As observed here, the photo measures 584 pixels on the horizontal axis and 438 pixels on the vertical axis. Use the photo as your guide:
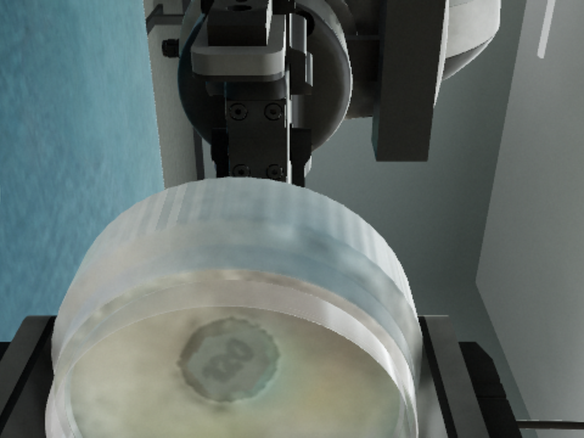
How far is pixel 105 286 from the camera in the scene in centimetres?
10.9

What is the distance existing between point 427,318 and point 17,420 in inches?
3.04

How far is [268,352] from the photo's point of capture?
0.366 feet

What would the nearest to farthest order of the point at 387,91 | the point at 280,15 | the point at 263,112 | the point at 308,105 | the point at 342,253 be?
the point at 342,253 < the point at 280,15 < the point at 263,112 < the point at 308,105 < the point at 387,91

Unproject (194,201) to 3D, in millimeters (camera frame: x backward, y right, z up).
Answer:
(-114, -17, 3)

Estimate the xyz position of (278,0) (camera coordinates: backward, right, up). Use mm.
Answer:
(-180, -4, 61)

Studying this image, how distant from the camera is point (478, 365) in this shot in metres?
0.122

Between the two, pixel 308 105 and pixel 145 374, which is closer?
pixel 145 374

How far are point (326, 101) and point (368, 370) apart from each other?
177 millimetres

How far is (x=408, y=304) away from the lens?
4.64 inches

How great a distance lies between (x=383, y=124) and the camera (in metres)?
0.303

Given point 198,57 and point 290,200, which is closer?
point 290,200

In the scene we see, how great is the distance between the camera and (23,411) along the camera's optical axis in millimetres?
111

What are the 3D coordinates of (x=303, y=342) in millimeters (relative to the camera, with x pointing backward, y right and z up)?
(-110, 2, -21)

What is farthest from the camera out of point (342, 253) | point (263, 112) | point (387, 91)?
point (387, 91)

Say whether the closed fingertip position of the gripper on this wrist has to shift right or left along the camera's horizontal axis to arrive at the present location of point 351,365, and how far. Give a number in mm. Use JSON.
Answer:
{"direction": "right", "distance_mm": 21}

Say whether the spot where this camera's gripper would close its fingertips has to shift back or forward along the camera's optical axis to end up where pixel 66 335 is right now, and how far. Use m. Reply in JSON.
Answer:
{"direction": "back", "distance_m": 0.023}

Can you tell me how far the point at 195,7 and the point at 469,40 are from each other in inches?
6.25

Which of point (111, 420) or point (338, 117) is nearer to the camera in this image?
point (111, 420)

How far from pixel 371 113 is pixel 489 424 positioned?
23.7 cm

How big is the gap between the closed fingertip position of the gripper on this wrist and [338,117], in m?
0.160

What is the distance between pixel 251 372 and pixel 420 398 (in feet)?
0.113

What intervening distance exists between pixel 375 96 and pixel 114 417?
0.763 ft

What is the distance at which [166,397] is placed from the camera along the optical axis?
0.384 feet

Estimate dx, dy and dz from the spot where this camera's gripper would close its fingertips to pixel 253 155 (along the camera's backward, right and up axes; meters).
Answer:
(-0.091, -0.003, 0.049)

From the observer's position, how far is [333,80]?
0.268 m

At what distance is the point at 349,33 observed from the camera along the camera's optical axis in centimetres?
30.7
